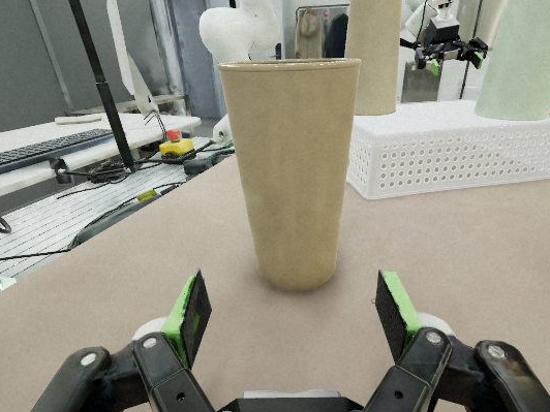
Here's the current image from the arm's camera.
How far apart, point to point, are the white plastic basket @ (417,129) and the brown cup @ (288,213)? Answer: 250 millimetres
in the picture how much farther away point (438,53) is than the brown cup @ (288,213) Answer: 485 millimetres
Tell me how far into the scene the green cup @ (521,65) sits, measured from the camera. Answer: 343 millimetres
